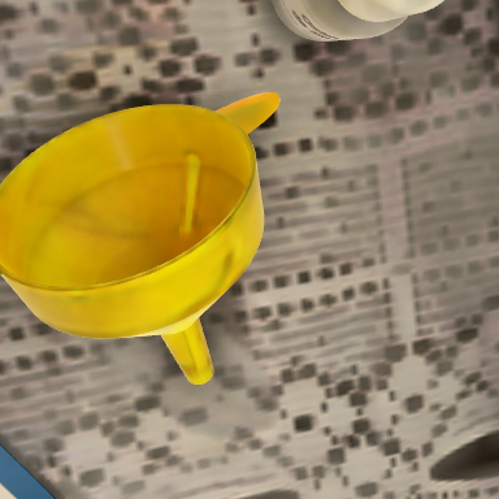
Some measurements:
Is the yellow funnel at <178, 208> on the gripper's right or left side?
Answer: left
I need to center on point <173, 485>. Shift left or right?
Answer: left
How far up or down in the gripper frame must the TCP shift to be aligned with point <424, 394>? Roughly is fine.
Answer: down by 8 cm
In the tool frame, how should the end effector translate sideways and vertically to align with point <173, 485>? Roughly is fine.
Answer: left by 2 cm / down by 10 cm
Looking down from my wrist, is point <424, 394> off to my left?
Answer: no
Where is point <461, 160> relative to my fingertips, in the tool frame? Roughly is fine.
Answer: right by 5 cm / down by 2 cm / forward by 8 cm
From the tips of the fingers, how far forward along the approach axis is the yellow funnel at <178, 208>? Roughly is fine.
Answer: 5 cm
